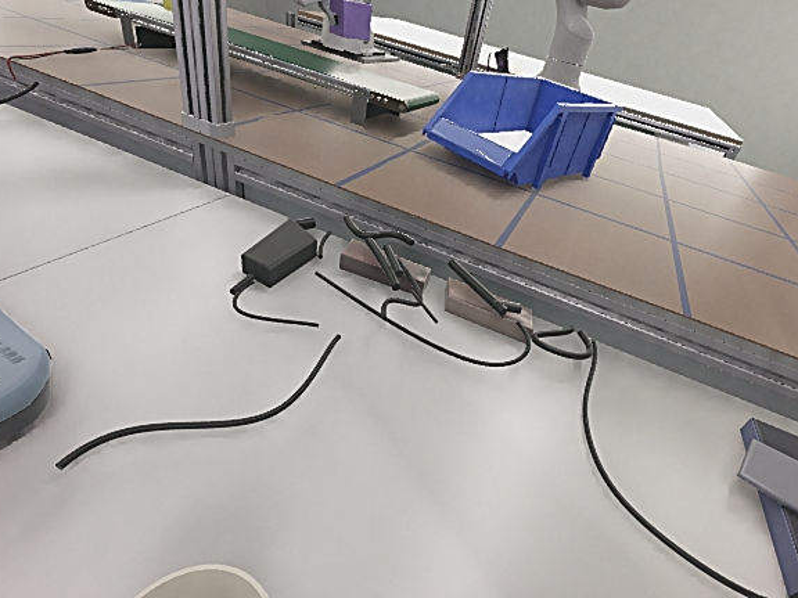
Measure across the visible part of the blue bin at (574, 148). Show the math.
Actual span: about 33.1 cm
Edges: (444, 101), (601, 156)
Apparent span = sqrt((601 - 444)^2 + (156 - 101)^2) = 166 px
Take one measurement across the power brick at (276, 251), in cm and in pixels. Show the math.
Actual span: about 5.7 cm
Edges: (265, 236), (292, 272)
Apparent span = sqrt((292 - 265)^2 + (272 - 236)^2) = 45 px
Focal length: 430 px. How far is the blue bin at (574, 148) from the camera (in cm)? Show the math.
Depth = focal length * actual span / apparent span = 430 * 33.1 / 166 = 85.7 cm
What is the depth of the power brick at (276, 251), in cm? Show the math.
Depth = focal length * actual span / apparent span = 430 * 5.7 / 45 = 54.5 cm
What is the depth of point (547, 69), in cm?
123.9
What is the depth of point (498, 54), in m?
2.036
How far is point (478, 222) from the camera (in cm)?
60.1
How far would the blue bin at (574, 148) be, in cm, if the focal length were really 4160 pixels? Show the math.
Depth = focal length * actual span / apparent span = 4160 * 33.1 / 166 = 829.5 cm
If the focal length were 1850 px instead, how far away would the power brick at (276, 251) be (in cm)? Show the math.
Depth = focal length * actual span / apparent span = 1850 * 5.7 / 45 = 234.3 cm
